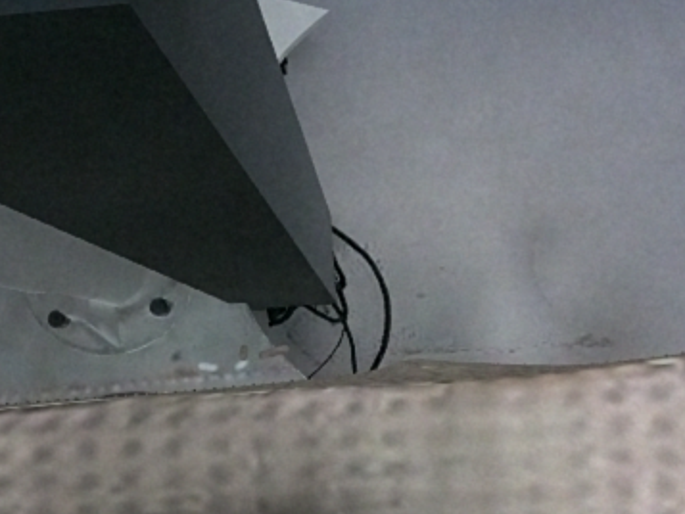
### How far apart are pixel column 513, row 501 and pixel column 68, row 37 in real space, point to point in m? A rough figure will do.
About 0.19 m.

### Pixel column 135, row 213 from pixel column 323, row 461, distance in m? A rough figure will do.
It comes to 0.26 m.

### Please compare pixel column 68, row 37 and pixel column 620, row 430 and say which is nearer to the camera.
Pixel column 620, row 430 is closer to the camera.

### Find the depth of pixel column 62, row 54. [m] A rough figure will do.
I'd estimate 0.19 m.

